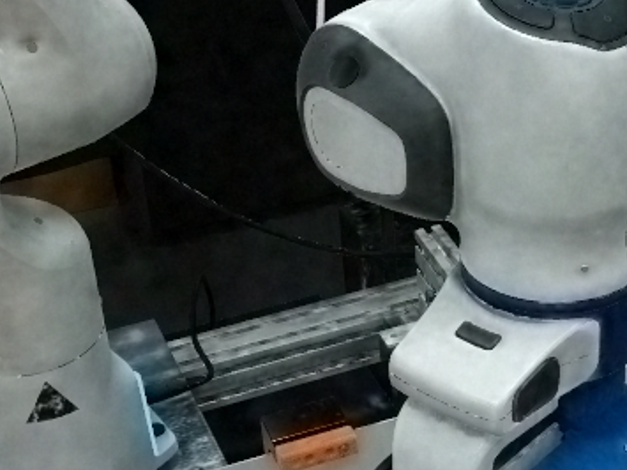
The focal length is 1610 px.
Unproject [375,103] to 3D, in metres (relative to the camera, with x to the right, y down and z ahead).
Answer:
(0.027, -0.057, 0.704)

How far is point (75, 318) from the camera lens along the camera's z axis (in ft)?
3.795

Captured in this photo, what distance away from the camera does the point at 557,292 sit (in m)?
0.696

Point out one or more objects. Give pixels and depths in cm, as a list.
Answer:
- small orange block [332,442]: 111.8 cm

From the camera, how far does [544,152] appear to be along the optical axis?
0.661 metres

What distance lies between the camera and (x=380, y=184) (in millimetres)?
722

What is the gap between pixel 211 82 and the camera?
77.02 inches

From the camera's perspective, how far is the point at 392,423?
3.786ft

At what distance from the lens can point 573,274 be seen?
0.694 metres

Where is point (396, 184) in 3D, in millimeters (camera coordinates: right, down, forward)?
(37, -22, 715)

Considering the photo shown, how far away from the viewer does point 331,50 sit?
72.8 centimetres
